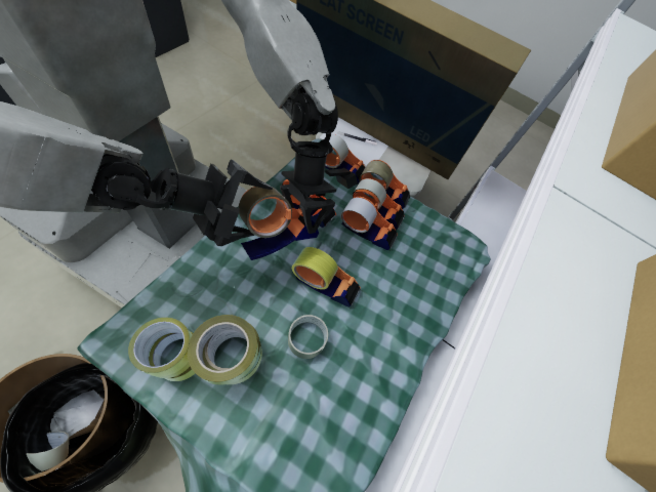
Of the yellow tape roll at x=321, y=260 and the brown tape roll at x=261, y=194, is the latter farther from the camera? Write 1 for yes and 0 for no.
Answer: 0
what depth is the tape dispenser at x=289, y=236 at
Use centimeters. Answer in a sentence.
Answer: I'd estimate 67.2 cm.
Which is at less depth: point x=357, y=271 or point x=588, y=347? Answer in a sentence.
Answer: It's point x=588, y=347.
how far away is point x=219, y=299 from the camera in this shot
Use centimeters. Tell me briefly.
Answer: 75.0 cm from the camera.
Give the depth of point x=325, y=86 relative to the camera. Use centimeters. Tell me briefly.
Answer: Around 53.3 cm.
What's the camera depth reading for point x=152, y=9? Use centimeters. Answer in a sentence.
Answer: It's about 161.6 cm away.
